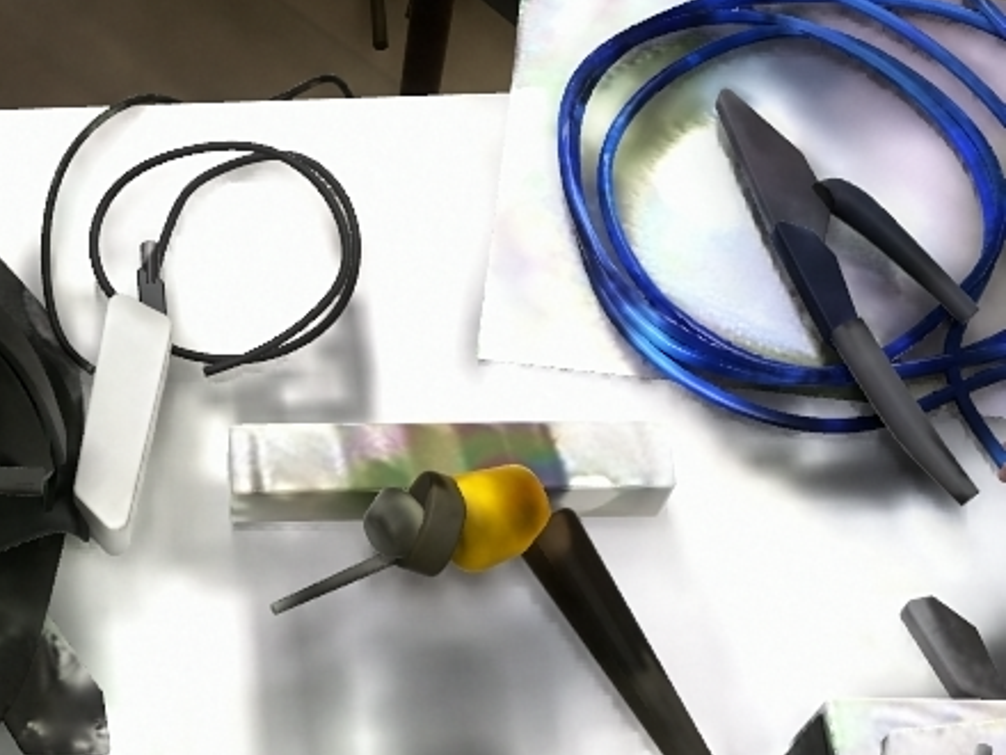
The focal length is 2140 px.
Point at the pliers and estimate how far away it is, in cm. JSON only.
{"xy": [796, 241], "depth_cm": 85.0}
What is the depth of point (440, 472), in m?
0.784
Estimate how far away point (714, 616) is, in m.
0.796
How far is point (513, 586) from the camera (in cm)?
79.7
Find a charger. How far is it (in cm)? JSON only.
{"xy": [99, 493], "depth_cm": 77.5}
